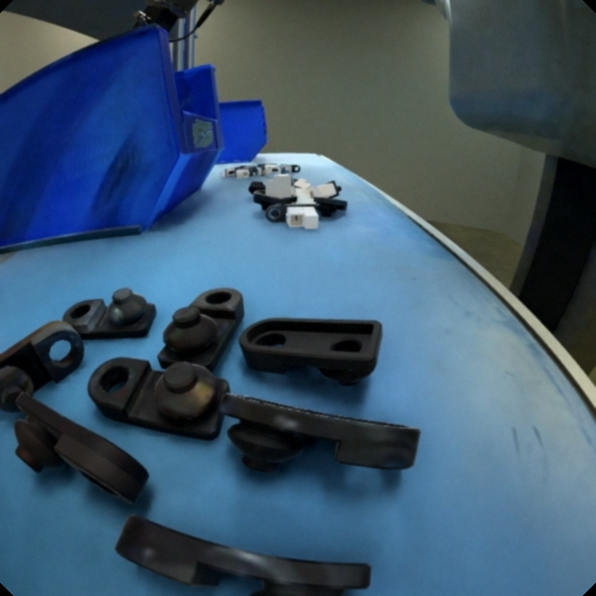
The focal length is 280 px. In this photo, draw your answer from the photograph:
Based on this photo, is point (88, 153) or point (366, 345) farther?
point (88, 153)

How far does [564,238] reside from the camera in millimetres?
249

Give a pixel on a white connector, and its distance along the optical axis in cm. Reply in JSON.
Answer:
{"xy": [281, 182], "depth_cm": 21.4}

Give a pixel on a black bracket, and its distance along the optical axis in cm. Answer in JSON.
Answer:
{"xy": [358, 345], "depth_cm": 8.6}

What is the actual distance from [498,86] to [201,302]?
286 millimetres

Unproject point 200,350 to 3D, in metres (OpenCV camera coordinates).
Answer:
(-0.031, 0.017, 0.086)

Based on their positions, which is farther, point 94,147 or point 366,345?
point 94,147

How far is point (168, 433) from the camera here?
0.069 metres

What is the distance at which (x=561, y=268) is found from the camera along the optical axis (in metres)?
0.261

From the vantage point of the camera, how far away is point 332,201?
22.7 cm

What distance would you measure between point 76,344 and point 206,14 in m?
0.334

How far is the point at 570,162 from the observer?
0.702ft

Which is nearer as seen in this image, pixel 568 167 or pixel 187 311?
pixel 187 311

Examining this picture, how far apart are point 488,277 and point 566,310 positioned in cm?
24.4

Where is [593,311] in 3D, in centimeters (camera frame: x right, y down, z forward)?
(36.3, 1.7, 21.3)

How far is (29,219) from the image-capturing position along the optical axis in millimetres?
196

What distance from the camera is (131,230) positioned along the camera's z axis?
0.687 feet

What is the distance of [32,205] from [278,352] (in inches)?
12.11

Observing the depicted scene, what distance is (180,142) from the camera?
18.7 cm

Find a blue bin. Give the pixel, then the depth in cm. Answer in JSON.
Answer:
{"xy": [105, 129], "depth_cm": 16.7}
